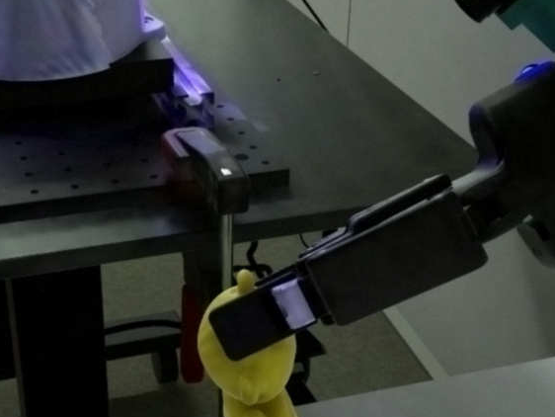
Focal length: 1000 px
I'm trying to figure out if the spot at [1, 227] or the spot at [520, 268] is closer to the camera. Which? -> The spot at [1, 227]
How much larger is the depth of the spot at [106, 324] than that of the spot at [279, 221]? -> 968 millimetres
Work out how far the spot at [41, 147] is from the spot at [106, 324]. -> 951 millimetres
Where along the depth axis is the spot at [373, 393], counting from the camera? -> 647 millimetres
From where this photo was taken, how far away is the spot at [34, 72]? -> 659 millimetres
